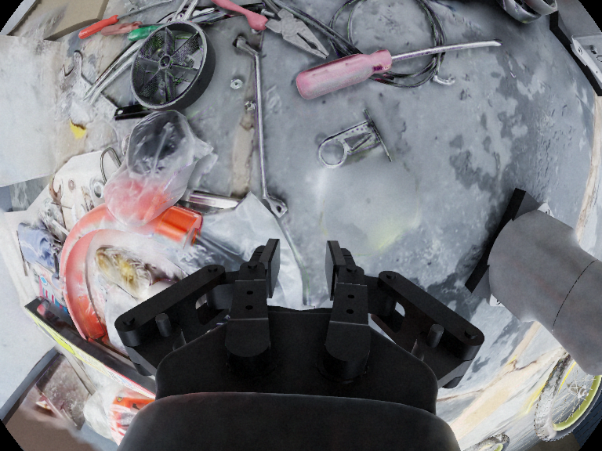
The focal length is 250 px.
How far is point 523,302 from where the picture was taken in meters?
0.216

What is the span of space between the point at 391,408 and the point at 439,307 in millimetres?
70

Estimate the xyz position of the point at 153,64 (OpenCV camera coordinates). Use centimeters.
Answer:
(-18.0, -19.7, 21.8)

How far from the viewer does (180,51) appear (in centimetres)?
20.5

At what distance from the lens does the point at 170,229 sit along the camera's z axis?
0.747 ft

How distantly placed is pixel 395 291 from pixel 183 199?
0.273 metres

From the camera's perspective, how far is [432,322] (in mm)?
77

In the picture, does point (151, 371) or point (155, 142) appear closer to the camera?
point (151, 371)

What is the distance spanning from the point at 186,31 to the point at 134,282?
1.187 ft

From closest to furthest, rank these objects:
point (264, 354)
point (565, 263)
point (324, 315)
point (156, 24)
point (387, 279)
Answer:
point (264, 354) → point (324, 315) → point (387, 279) → point (565, 263) → point (156, 24)

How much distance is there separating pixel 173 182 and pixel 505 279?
1.415ft

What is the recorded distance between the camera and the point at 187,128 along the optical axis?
244 mm

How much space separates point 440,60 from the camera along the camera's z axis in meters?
0.217

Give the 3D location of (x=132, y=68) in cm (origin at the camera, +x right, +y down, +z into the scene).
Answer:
(-20.1, -18.7, 20.3)

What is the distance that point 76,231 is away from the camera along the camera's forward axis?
0.234 metres

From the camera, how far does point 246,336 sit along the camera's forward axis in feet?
0.198

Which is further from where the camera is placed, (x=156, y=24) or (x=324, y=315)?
(x=156, y=24)
